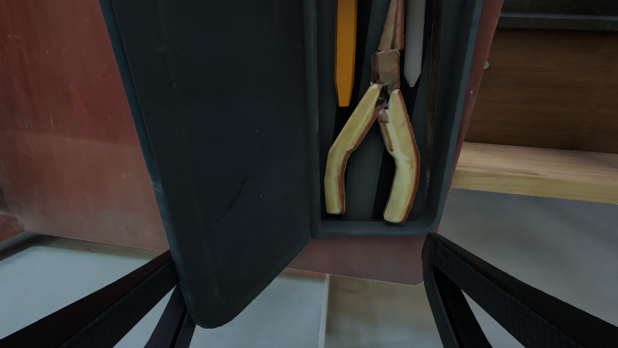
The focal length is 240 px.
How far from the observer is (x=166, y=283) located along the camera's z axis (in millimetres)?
71

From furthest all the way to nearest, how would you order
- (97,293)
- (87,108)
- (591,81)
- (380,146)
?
(591,81)
(87,108)
(380,146)
(97,293)

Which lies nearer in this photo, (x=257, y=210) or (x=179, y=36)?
(x=179, y=36)

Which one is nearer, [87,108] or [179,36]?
[179,36]

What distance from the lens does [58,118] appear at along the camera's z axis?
0.179m

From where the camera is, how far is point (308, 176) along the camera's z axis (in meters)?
0.142

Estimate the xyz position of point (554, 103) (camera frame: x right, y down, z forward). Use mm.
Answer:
(283, -81, 271)

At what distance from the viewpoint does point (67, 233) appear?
217mm

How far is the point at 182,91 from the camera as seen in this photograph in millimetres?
68

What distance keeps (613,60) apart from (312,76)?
1.158 ft

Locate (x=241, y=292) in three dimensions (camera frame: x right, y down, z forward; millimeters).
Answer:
(-29, 51, 103)

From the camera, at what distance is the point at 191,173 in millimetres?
74

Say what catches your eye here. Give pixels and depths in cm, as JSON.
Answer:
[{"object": "yellow handled pliers", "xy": [400, 146], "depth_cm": 13.5}, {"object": "utility knife", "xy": [342, 43], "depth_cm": 12.2}, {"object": "thin brown file", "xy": [434, 42], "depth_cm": 12.1}, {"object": "slim grey pointed strip", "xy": [416, 40], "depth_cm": 12.2}]

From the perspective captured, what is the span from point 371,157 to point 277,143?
67 millimetres

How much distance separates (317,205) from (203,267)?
0.081 m

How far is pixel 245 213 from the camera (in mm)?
98

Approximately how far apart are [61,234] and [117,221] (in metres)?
0.067

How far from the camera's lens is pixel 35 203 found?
21.1cm
